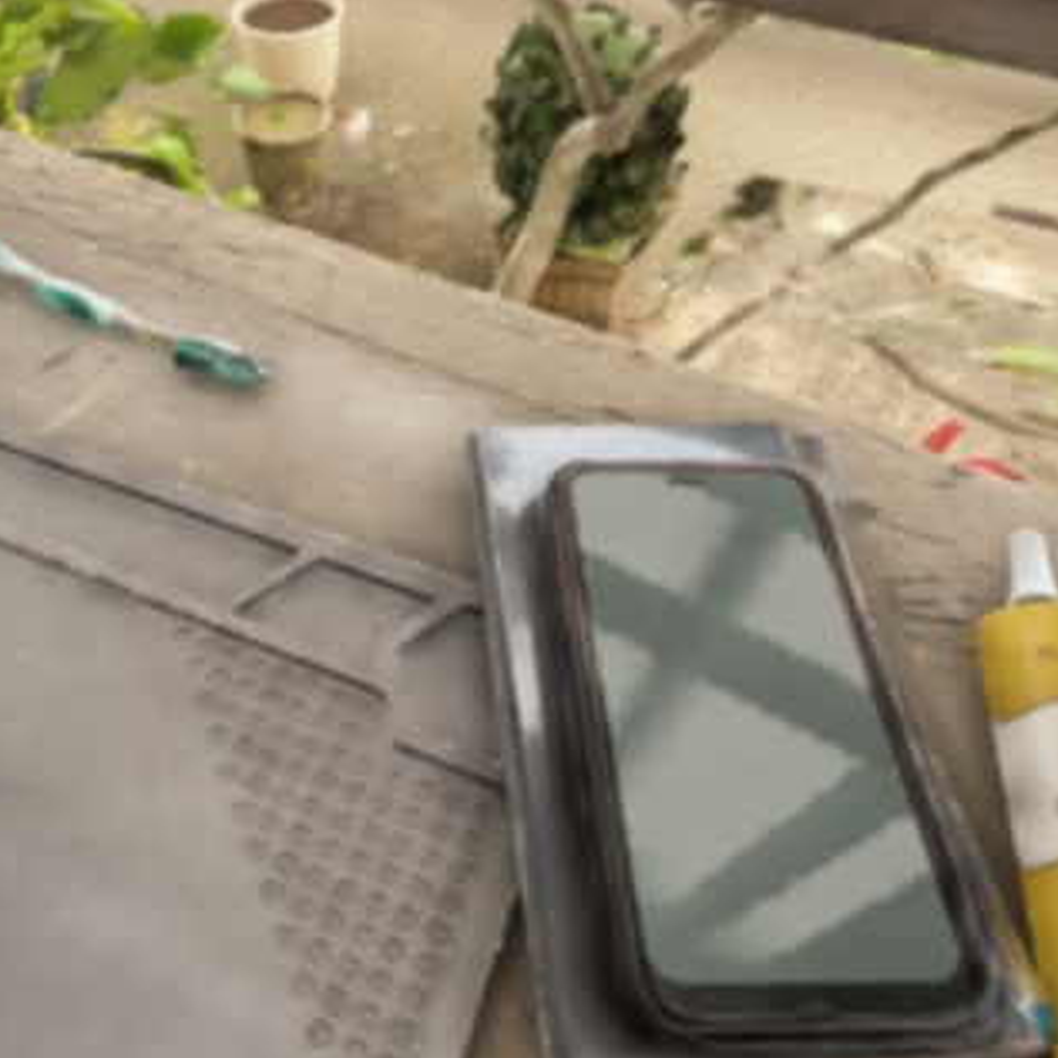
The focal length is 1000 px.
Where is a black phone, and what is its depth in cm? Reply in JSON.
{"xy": [683, 670], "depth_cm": 24.9}
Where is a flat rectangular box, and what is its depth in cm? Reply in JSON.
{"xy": [529, 696], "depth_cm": 25.5}
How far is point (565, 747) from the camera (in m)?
0.247
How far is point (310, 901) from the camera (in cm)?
24.1
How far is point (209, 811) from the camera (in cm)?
25.5
